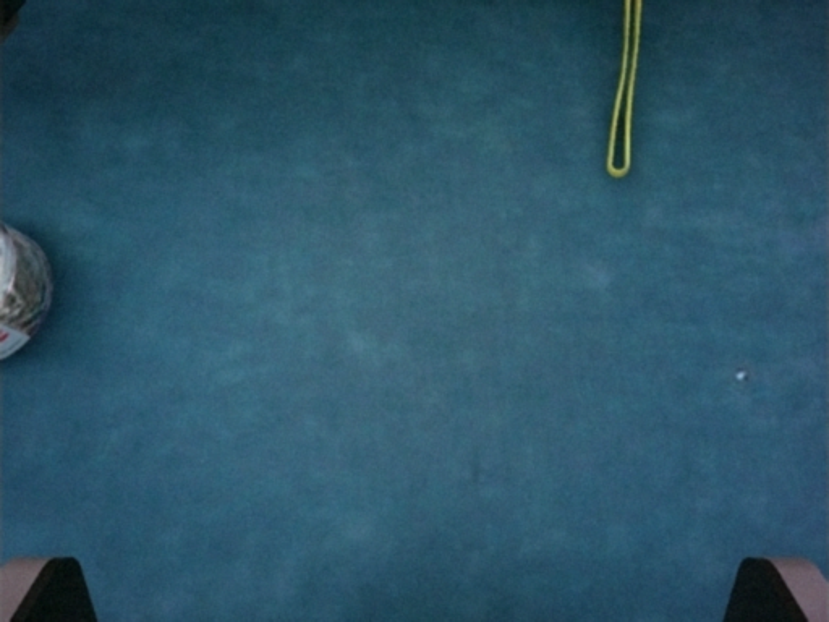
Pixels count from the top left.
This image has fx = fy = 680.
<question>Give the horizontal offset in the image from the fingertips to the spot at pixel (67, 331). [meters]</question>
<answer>Should be 0.140 meters left.</answer>
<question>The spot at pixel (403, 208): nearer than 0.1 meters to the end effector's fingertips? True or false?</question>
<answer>False.</answer>
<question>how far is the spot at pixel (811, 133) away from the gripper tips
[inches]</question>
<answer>The spot at pixel (811, 133) is 11.4 inches away.</answer>
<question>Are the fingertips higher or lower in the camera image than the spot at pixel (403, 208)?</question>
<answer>The fingertips are lower in the camera image.</answer>
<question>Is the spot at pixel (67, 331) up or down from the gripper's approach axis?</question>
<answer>It's down in the gripper's frame.</answer>
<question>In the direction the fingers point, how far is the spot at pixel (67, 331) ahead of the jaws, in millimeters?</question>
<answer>Something like 172 millimeters.</answer>
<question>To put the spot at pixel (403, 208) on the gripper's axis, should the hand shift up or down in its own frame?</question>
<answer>It's down.</answer>
